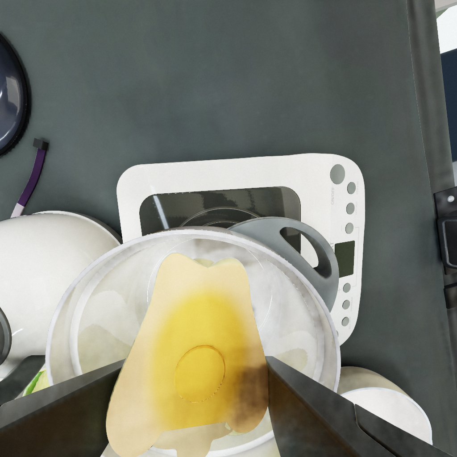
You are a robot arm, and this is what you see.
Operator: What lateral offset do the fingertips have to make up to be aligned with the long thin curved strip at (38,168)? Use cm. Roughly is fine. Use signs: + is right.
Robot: -16
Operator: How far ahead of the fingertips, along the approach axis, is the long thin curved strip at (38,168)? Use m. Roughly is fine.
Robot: 0.07
